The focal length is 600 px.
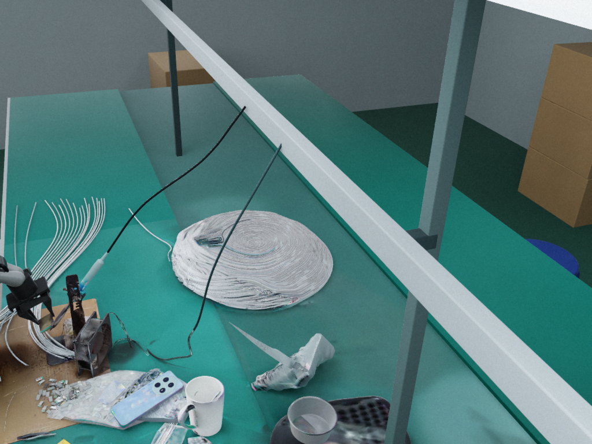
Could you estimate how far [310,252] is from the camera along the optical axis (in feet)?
6.291

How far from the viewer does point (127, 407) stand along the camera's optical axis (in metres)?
1.372

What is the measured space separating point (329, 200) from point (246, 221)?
1095 mm

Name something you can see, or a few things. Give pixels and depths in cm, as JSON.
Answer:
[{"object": "tub", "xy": [310, 412], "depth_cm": 135.1}, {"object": "silver bag", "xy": [294, 369], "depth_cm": 142.2}, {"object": "white mug", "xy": [203, 412], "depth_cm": 129.1}, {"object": "brown cardboard sheet", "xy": [22, 408], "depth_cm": 138.6}, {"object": "black cooling fan", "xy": [92, 338], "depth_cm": 143.3}]

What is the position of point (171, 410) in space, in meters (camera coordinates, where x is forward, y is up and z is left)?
(1.371, -0.432, 0.286)

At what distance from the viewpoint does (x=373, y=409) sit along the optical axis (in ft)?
4.524

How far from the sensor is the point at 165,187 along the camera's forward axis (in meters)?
1.402

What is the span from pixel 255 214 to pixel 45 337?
800 mm

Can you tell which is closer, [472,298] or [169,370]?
[472,298]

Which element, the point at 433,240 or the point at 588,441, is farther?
the point at 433,240

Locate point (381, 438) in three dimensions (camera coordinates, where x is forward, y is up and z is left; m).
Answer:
(1.306, -0.474, -0.187)

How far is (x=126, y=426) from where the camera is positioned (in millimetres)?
1333

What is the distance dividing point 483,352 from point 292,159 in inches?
22.73

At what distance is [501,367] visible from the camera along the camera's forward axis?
0.633 m

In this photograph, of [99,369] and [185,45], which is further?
[185,45]

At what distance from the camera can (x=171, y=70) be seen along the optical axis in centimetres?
249.6

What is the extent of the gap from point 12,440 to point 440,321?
1.049 metres

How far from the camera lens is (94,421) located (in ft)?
4.428
